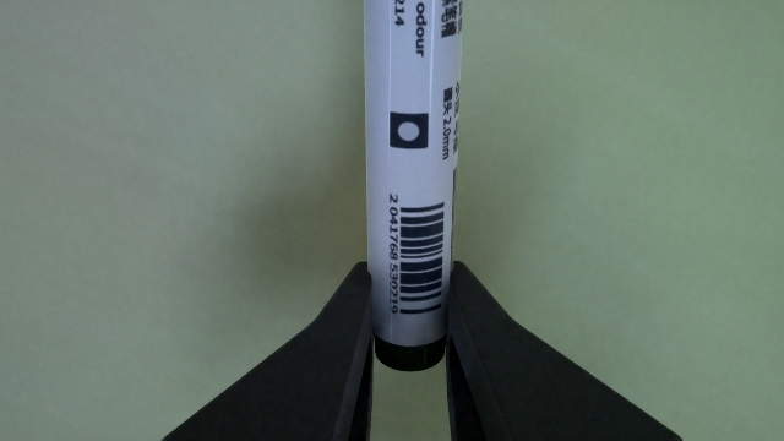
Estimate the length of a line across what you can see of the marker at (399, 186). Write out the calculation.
Actual size ≈ 1.5 cm
Endpoints: (366, 186), (456, 186)
Size in the image = 456 - 366 = 90 px
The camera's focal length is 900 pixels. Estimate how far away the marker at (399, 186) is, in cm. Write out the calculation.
Depth = focal length * actual size / size in the image = 900 * 1.5 / 90 = 15.0 cm
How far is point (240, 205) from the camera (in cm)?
32.0
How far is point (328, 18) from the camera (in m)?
0.292
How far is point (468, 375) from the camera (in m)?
0.135
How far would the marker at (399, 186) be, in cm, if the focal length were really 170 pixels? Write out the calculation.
Depth = focal length * actual size / size in the image = 170 * 1.5 / 90 = 2.8 cm
